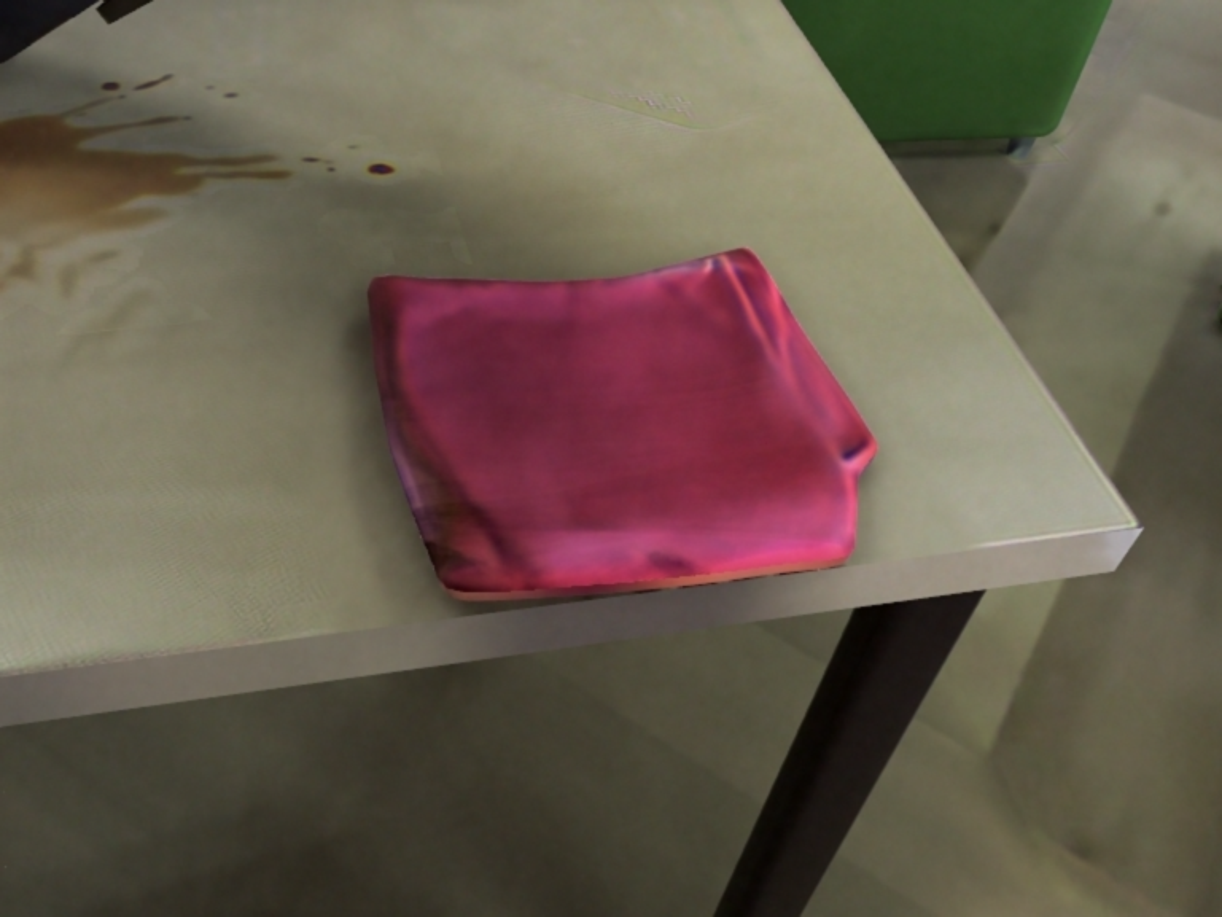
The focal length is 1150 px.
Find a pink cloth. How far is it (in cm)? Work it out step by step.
Location: (586, 414)
Edges: (388, 442), (855, 406)
Size in the image = sqrt((855 - 388)^2 + (442 - 406)^2) = 468 px
Physical size: about 16.5 cm
Distance from the camera = focal length * physical size / size in the image = 1150 * 16.5 / 468 = 40.5 cm
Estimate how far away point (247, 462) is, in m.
0.38
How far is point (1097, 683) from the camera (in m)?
1.28
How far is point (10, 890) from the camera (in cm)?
100.8
